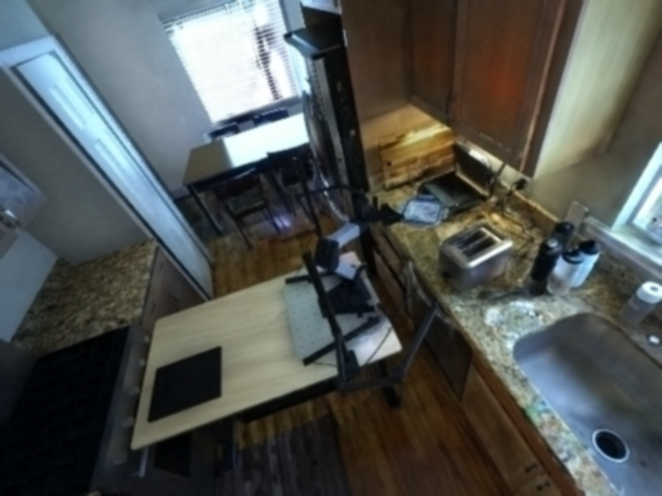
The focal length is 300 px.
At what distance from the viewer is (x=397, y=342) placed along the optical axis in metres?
1.33

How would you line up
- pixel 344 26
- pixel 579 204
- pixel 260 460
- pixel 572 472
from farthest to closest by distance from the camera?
pixel 260 460, pixel 344 26, pixel 579 204, pixel 572 472

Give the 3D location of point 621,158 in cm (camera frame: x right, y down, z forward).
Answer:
(100.1, -31.0, 104.1)

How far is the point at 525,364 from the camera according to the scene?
1308mm

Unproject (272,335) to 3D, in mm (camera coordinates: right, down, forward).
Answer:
(-292, 434, 1500)

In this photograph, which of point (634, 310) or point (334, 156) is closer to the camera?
point (634, 310)

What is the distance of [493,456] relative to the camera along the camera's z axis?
151.0 centimetres

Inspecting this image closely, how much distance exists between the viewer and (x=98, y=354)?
154.4 cm

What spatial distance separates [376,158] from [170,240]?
1.74 metres

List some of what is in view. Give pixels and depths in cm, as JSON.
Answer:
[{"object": "silver bread toaster", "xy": [475, 243], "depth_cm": 128.2}, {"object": "cylindrical container", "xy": [632, 317], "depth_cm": 107.9}, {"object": "cupboard door", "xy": [422, 40], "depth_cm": 135.9}, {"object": "sink cabinet door", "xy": [497, 435], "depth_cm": 137.9}]

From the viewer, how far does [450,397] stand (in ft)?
6.17

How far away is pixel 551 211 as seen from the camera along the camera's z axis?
141.1 cm

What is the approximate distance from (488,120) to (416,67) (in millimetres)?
555

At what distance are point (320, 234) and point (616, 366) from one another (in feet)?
4.39

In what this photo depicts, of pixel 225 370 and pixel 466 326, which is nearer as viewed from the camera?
pixel 466 326

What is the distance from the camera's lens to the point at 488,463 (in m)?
1.62

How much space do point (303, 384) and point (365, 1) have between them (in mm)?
1726

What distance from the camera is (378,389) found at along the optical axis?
6.583ft
